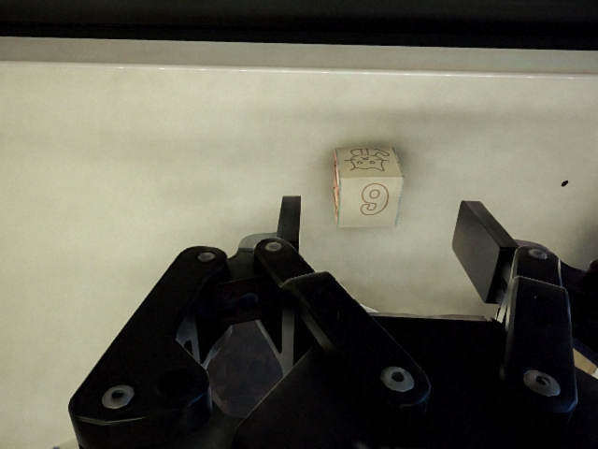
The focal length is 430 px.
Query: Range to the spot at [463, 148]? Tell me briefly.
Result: Roughly 218 mm from the viewpoint.
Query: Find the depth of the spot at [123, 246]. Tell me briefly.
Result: About 259 mm.
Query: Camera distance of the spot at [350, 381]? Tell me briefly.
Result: Estimated at 79 mm.
